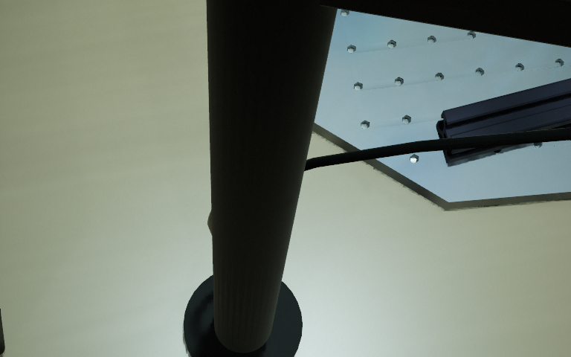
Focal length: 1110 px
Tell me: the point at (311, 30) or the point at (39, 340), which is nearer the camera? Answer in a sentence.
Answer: Between the point at (39, 340) and the point at (311, 30), the nearer to the camera turns out to be the point at (311, 30).
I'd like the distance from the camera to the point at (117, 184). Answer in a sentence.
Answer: Along the camera's viewing axis, the point at (117, 184) is 646 millimeters out.
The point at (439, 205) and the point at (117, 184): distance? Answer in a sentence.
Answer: The direct distance between the point at (439, 205) and the point at (117, 184) works out to 189 millimeters.
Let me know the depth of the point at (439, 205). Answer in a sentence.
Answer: From where the picture was taken, the point at (439, 205) is about 652 millimeters away.
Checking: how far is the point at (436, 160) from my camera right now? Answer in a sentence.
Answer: The point at (436, 160) appears at a camera distance of 649 millimeters.
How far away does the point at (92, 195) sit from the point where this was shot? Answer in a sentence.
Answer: Along the camera's viewing axis, the point at (92, 195) is 643 millimeters out.
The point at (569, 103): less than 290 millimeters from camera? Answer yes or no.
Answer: No.
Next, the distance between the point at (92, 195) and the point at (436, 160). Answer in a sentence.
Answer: Between the point at (92, 195) and the point at (436, 160), the distance is 201 millimeters.
